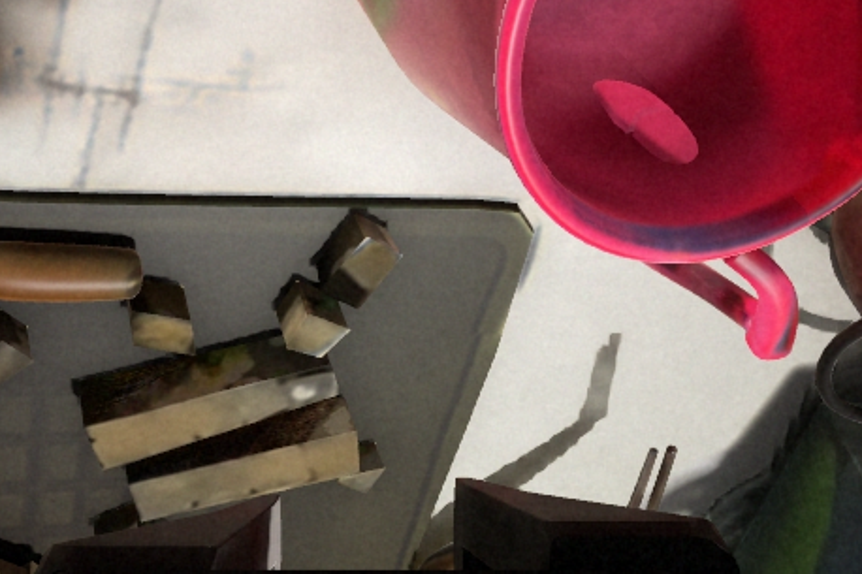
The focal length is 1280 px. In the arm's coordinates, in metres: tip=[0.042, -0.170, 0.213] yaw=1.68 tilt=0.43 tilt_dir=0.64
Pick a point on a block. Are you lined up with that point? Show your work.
Block: pixel (379, 255)
Where the gripper would land: (230, 110)
Error right in the picture ≈ 0.035 m
Error up in the picture ≈ -0.040 m
Picture right, in the arm's axes = (cos(yaw), sin(yaw)) = (cos(1.68), sin(1.68)) = (-0.109, 0.994)
Picture up, in the arm's axes = (-sin(yaw), cos(yaw)) = (-0.994, -0.109)
Move = error right * picture right + error up * picture up = 0.035 * (-0.109, 0.994) + (-0.040) * (-0.994, -0.109) = (0.036, 0.039) m
Goal = tip + move = (0.042, -0.170) + (0.036, 0.039) = (0.078, -0.131) m
Distance to move = sqrt(0.036^2 + 0.039^2) = 0.053 m
Lined up (within 0.02 m)? 0.053 >= 0.02, so no
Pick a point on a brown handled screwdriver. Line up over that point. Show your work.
Brown handled screwdriver: pixel (87, 279)
Where the gripper would land: (230, 110)
Error right in the picture ≈ -0.042 m
Error up in the picture ≈ -0.033 m
Picture right, in the arm's axes = (cos(yaw), sin(yaw)) = (cos(1.68), sin(1.68)) = (-0.109, 0.994)
Picture up, in the arm's axes = (-sin(yaw), cos(yaw)) = (-0.994, -0.109)
Move = error right * picture right + error up * picture up = -0.042 * (-0.109, 0.994) + (-0.033) * (-0.994, -0.109) = (0.037, -0.038) m
Goal = tip + move = (0.042, -0.170) + (0.037, -0.038) = (0.079, -0.208) m
Distance to move = sqrt(0.037^2 + (-0.038)^2) = 0.053 m
Lined up to begin with (within 0.02 m)? 0.053 >= 0.02, so no
